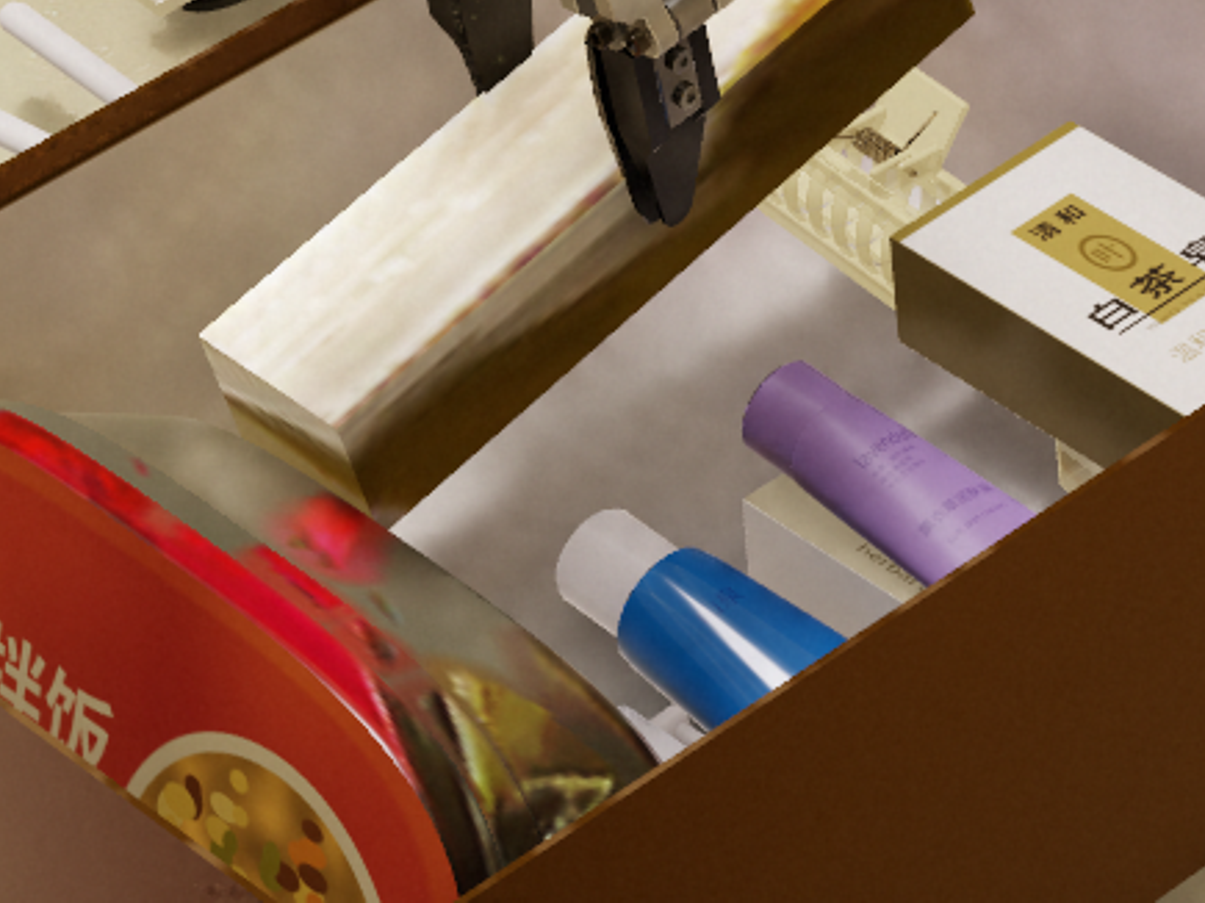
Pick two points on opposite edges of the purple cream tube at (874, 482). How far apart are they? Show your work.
Physical span ~ 2.5 cm
Edge pixels: (847, 523), (910, 429)
Apparent span = sqrt((910 - 847)**2 + (523 - 429)**2) = 113 px
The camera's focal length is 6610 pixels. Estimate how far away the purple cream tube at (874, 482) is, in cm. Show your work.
Distance = focal length * physical span / apparent span = 6610 * 2.5 / 113 = 146.2 cm
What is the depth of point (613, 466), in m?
1.477
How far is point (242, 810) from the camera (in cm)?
127.8
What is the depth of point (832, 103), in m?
1.442
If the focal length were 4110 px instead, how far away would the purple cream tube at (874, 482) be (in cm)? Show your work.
Distance = focal length * physical span / apparent span = 4110 * 2.5 / 113 = 90.9 cm
